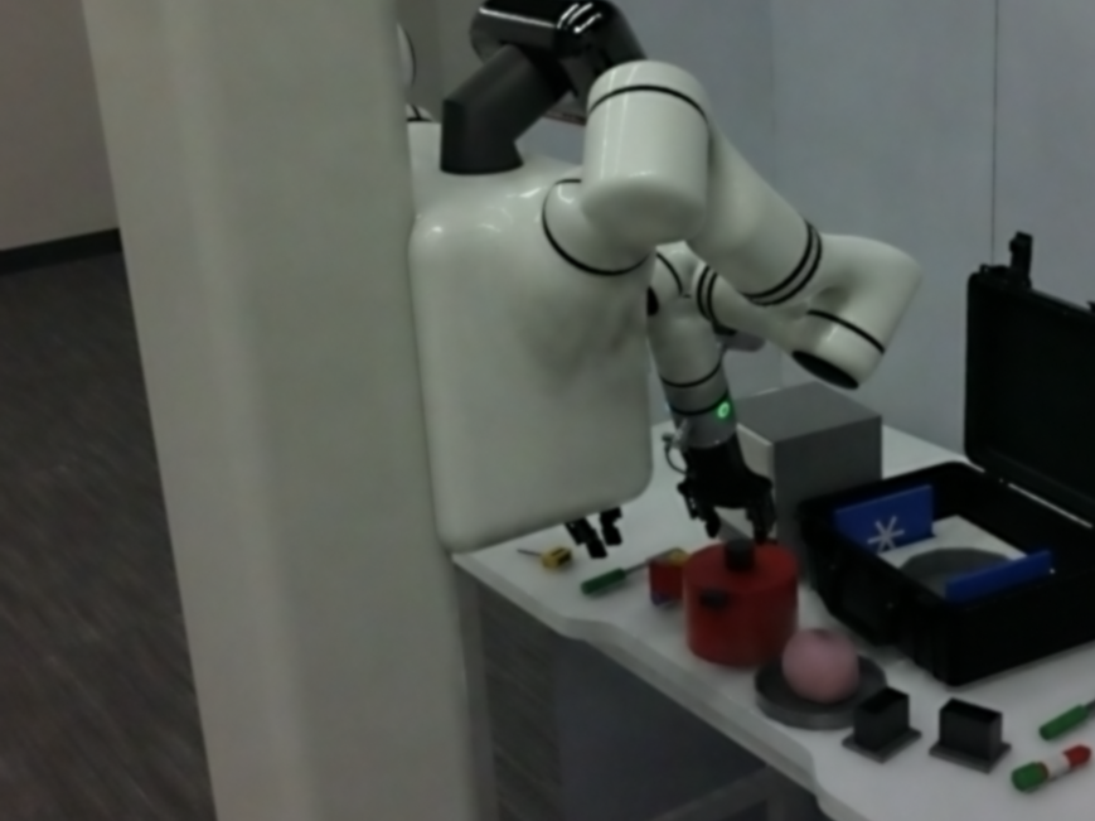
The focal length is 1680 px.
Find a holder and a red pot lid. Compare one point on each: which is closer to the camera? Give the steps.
Holder: at (883, 724), depth ≈ 148.4 cm
Red pot lid: at (750, 576), depth ≈ 165.3 cm
Depths: 148.4 < 165.3
Closer: holder
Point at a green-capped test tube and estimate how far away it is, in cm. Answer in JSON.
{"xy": [1067, 758], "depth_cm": 144.5}
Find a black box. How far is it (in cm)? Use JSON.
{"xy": [1062, 444], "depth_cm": 173.9}
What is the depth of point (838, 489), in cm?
181.7
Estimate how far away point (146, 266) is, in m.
1.227
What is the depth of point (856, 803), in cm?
142.4
